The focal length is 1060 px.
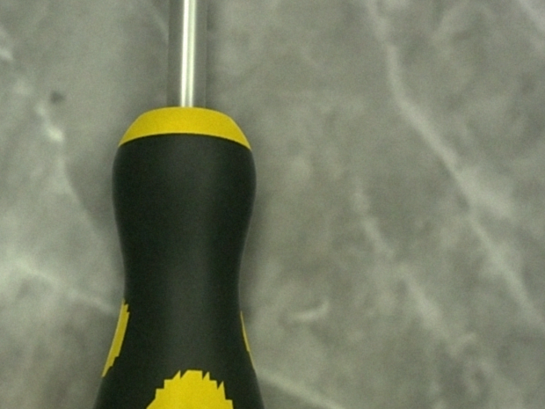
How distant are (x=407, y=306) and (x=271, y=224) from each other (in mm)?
25

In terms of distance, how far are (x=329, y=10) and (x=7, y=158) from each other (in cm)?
5.9

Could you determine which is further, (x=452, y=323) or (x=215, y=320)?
(x=452, y=323)

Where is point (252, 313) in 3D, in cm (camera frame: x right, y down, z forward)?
(-0.3, 1.7, 16.5)

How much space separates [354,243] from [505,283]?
0.081 ft

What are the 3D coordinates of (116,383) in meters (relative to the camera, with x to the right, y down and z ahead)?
(-0.021, 0.024, 0.141)

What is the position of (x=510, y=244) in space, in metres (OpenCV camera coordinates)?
(0.038, 0.006, 0.170)

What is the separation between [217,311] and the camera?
5.69 inches

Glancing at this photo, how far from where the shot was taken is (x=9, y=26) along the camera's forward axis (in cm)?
17.6

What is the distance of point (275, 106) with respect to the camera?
0.573ft

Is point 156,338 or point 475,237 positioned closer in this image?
point 156,338

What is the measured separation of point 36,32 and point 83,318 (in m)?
0.049

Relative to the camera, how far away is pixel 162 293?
14.4 cm

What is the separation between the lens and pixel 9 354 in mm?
162

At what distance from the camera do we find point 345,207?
171 millimetres

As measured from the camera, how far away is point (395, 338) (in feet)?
0.542

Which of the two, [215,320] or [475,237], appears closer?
[215,320]

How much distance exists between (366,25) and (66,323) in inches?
2.76

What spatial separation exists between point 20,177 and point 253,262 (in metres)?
0.040

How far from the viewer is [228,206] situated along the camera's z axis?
0.148 meters

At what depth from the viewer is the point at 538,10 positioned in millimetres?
181
